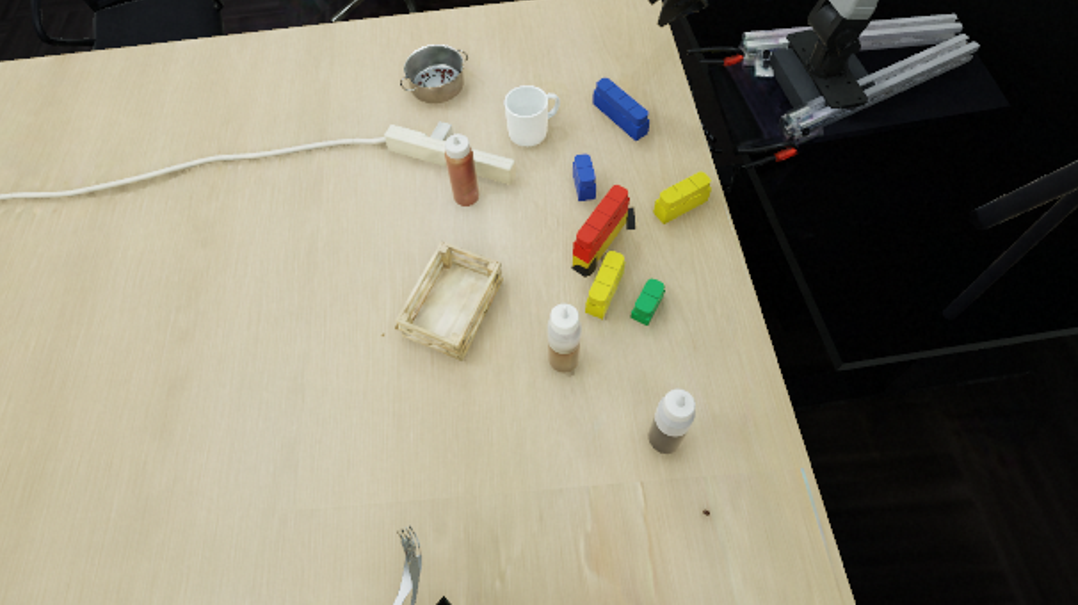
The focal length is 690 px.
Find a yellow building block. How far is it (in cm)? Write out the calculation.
Pixel: (603, 283)
Endpoints: (592, 314), (619, 253)
Span in the image = sqrt((619 - 592)^2 + (314 - 253)^2) = 67 px
True span ≈ 10.8 cm
Distance from the camera = focal length * true span / span in the image = 690 * 10.8 / 67 = 111.2 cm
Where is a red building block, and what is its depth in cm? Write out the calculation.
Pixel: (619, 196)
Endpoints: (576, 257), (626, 188)
Span in the image = sqrt((626 - 576)^2 + (257 - 188)^2) = 85 px
True span ≈ 13.9 cm
Distance from the camera = focal length * true span / span in the image = 690 * 13.9 / 85 = 112.8 cm
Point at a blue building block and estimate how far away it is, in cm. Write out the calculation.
Pixel: (630, 121)
Endpoints: (596, 86), (647, 131)
Span in the image = sqrt((647 - 596)^2 + (131 - 86)^2) = 68 px
True span ≈ 13.1 cm
Distance from the camera = focal length * true span / span in the image = 690 * 13.1 / 68 = 132.9 cm
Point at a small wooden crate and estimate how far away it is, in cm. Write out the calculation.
Pixel: (443, 306)
Endpoints: (426, 346), (473, 252)
Span in the image = sqrt((473 - 426)^2 + (346 - 252)^2) = 105 px
True span ≈ 16.8 cm
Distance from the camera = focal length * true span / span in the image = 690 * 16.8 / 105 = 110.4 cm
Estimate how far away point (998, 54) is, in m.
1.334
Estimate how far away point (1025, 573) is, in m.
1.478
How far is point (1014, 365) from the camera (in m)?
1.616
